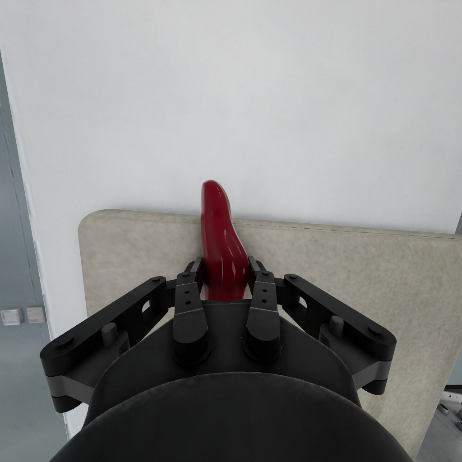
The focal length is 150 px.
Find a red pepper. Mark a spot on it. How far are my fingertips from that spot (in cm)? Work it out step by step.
Where the fingertips would meet: pixel (225, 268), depth ≈ 15.1 cm
Red pepper: pixel (223, 235), depth ≈ 12.5 cm
Forward = object depth - fingertip depth = 12.5 - 15.1 = -2.6 cm
Right of the fingertips ≈ -0.1 cm
Down from the fingertips ≈ -3.3 cm
Total distance = sqrt(forward^2 + right^2 + down^2) = sqrt((-2.6)^2 + (-0.1)^2 + (-3.3)^2) = 4.2 cm
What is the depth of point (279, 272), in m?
0.167
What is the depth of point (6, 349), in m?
1.001
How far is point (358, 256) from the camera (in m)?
0.173
